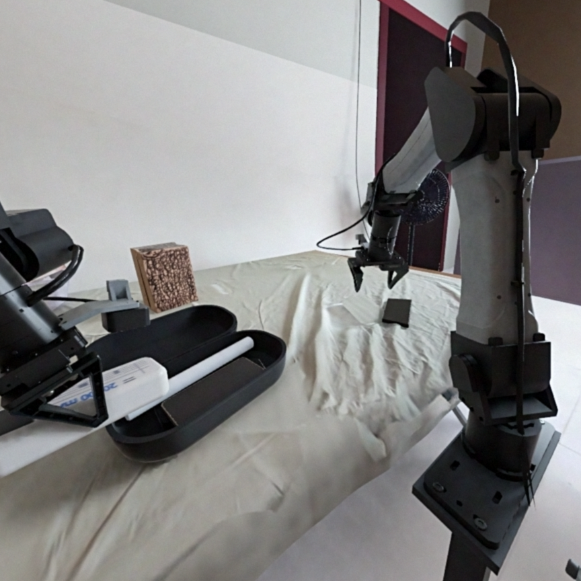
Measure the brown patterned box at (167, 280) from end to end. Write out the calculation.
True size ≈ 22.0 cm
Opposite edges: (158, 244), (174, 308)
Size in the image = sqrt((174 - 158)^2 + (308 - 244)^2) = 66 px
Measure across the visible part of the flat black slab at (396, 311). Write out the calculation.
True size ≈ 7.2 cm
Opposite edges: (384, 310), (410, 313)
Size in the image = sqrt((410 - 384)^2 + (313 - 310)^2) = 26 px
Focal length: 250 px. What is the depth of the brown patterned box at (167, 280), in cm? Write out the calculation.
Depth = focal length * true size / size in the image = 250 * 22.0 / 66 = 83.3 cm
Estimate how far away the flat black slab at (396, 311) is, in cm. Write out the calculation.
Depth = focal length * true size / size in the image = 250 * 7.2 / 26 = 69.2 cm
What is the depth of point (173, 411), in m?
0.374
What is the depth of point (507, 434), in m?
0.253
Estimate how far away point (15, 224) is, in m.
0.248
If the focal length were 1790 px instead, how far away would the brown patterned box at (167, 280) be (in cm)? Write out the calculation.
Depth = focal length * true size / size in the image = 1790 * 22.0 / 66 = 596.7 cm
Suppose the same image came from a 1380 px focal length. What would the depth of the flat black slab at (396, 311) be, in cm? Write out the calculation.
Depth = focal length * true size / size in the image = 1380 * 7.2 / 26 = 382.2 cm
